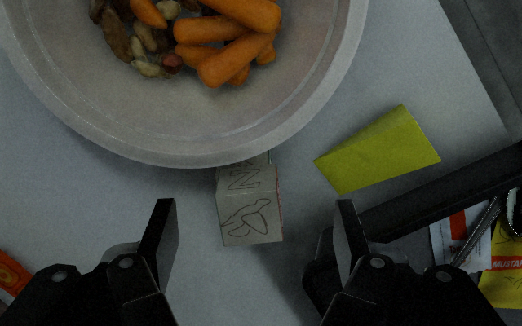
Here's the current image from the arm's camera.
**What gripper opening do I need for the yellow block at (383, 158)? Roughly is fine. Reply in plain English.**
That'd be about 0.03 meters.

**I'm about to grab the printed block at (254, 209). How wide is it? Roughly is fine. Reply in plain English.**
Approximately 0.03 meters.

**What distance separates the yellow block at (383, 158) from the camera? Roughly is fine. Reply in plain English.**
I'd say 0.26 meters.

